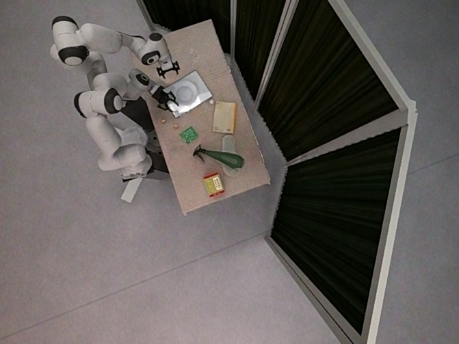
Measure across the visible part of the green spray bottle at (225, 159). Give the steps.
True span ≈ 22.4 cm
Opposite edges: (211, 157), (244, 162)
Apparent span = √((244 - 211)² + (162 - 157)²) = 33 px
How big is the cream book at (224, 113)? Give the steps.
True span ≈ 20.9 cm
Opposite edges: (223, 132), (226, 102)
Apparent span = √((226 - 223)² + (132 - 102)²) = 30 px
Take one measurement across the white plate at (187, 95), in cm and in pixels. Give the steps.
True span ≈ 17.8 cm
Opposite edges: (180, 81), (190, 104)
Apparent span = √((190 - 180)² + (104 - 81)²) = 25 px
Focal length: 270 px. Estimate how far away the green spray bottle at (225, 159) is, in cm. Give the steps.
Distance from the camera = focal length × true span / apparent span = 270 × 22.4 / 33 = 183.3 cm
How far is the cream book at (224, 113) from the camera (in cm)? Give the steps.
Distance from the camera = focal length × true span / apparent span = 270 × 20.9 / 30 = 188.1 cm
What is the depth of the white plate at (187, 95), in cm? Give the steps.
Distance from the camera = focal length × true span / apparent span = 270 × 17.8 / 25 = 192.2 cm
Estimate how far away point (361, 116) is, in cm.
104.4
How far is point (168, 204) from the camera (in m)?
2.462
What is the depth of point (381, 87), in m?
0.859
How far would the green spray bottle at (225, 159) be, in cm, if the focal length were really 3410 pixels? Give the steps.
Distance from the camera = focal length × true span / apparent span = 3410 × 22.4 / 33 = 2314.7 cm
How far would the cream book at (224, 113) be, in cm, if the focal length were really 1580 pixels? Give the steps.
Distance from the camera = focal length × true span / apparent span = 1580 × 20.9 / 30 = 1100.7 cm
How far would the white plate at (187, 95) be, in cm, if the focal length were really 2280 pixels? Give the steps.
Distance from the camera = focal length × true span / apparent span = 2280 × 17.8 / 25 = 1623.4 cm
